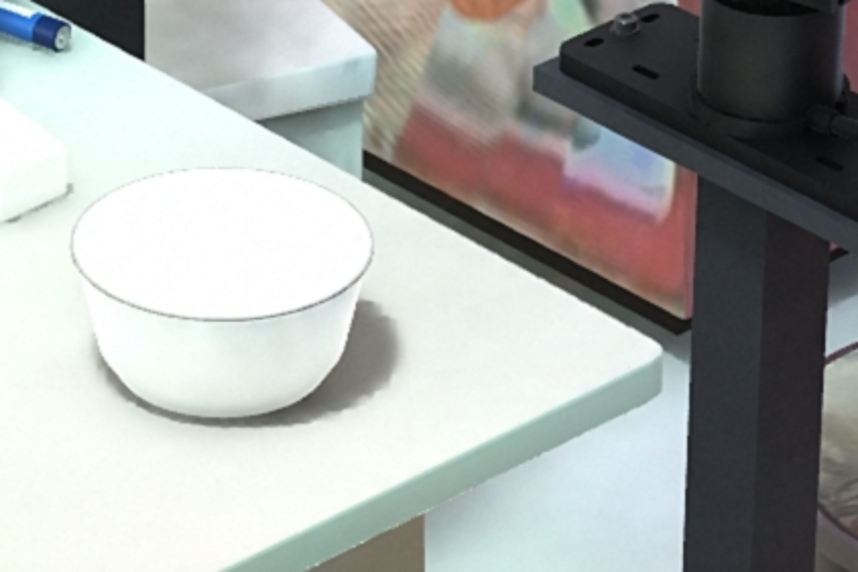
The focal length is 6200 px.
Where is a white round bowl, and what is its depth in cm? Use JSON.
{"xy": [190, 290], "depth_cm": 254.7}
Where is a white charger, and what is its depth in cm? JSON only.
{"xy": [15, 161], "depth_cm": 261.1}
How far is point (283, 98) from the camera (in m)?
3.197
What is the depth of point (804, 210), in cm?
262.5
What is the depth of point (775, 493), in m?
2.749
